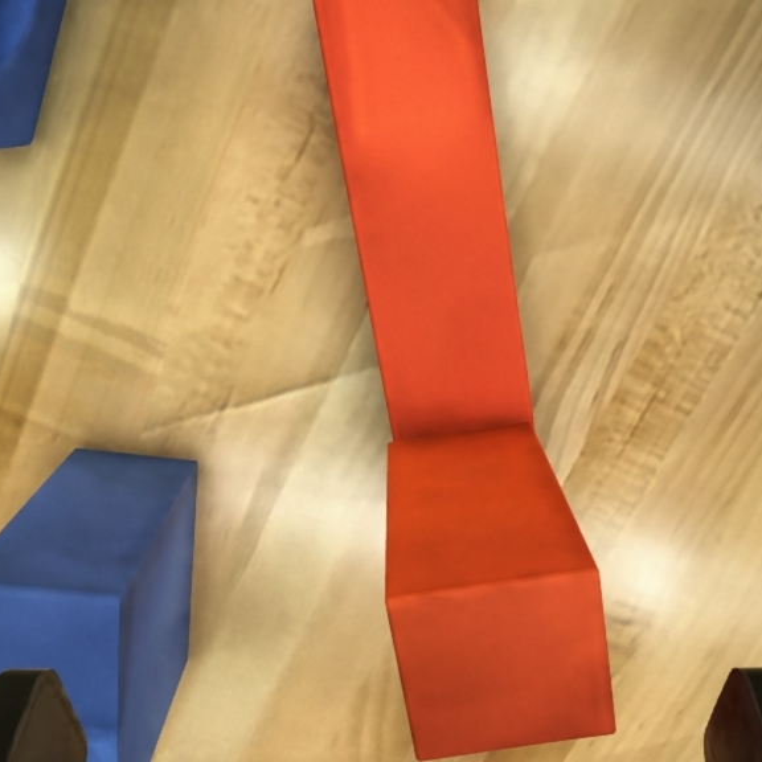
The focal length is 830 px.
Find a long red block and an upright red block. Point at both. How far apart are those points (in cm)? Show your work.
Long red block: pixel (435, 61), depth ≈ 18.6 cm
Upright red block: pixel (503, 540), depth ≈ 15.6 cm
Gap in the image plane ≈ 10.2 cm
Depth gap = 18.6 − 15.6 = 3.0 cm
Distance = √(gap in the image plane² + depth gap²) = √(10.2² + 3.0²) = 10.6 cm
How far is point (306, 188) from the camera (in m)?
0.232
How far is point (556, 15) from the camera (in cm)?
21.9
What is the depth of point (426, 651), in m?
0.146
